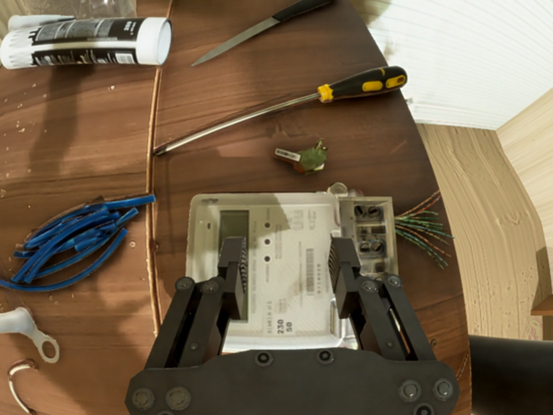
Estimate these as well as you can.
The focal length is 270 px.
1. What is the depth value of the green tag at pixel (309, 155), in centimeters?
Maybe 19.6 cm.
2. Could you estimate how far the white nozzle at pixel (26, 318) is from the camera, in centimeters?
About 14.0 cm.
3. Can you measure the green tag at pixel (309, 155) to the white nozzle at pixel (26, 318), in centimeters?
About 26.3 cm, straight-line.
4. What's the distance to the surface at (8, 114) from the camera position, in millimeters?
Around 188 mm.
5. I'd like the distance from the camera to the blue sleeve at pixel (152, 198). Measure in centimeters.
The depth is 19.7 cm.
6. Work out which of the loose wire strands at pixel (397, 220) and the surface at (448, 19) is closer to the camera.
The loose wire strands at pixel (397, 220) is nearer the lens.
